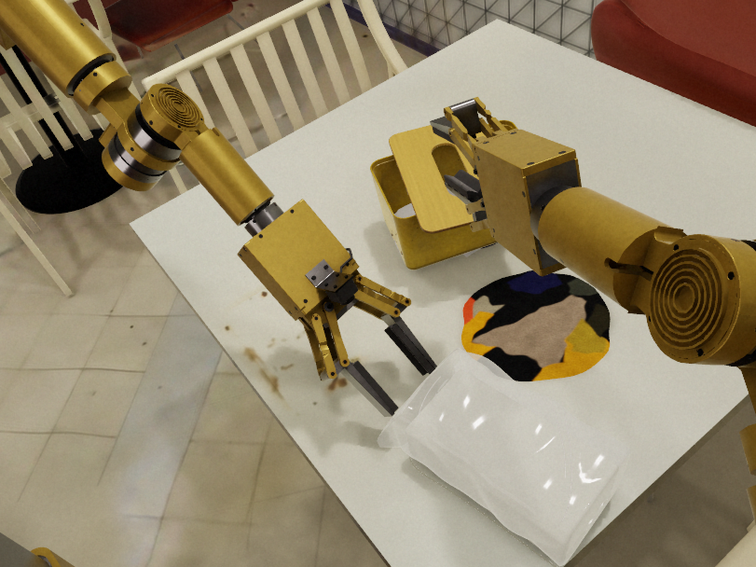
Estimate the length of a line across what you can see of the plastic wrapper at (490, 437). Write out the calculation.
True size ≈ 20.3 cm
Edges: (417, 387), (601, 513)
Size in the image = sqrt((601 - 417)^2 + (513 - 387)^2) = 223 px
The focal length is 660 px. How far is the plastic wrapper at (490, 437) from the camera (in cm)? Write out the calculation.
Depth = focal length * true size / size in the image = 660 * 20.3 / 223 = 60.1 cm
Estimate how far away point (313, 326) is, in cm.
67.0
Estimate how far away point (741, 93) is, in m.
1.004
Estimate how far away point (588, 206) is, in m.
0.392
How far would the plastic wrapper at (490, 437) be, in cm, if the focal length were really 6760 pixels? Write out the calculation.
Depth = focal length * true size / size in the image = 6760 * 20.3 / 223 = 615.4 cm
